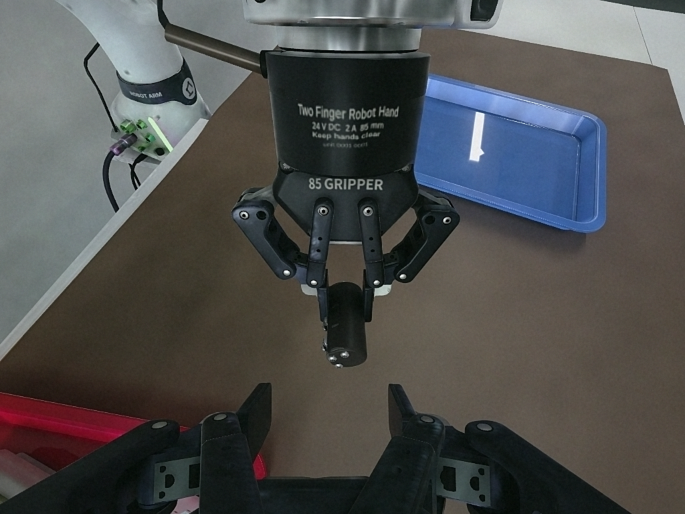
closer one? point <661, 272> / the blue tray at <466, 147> Point <661, 272>.
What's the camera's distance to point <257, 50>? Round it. Somewhere near 156cm.
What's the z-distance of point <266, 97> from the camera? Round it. Around 58cm.
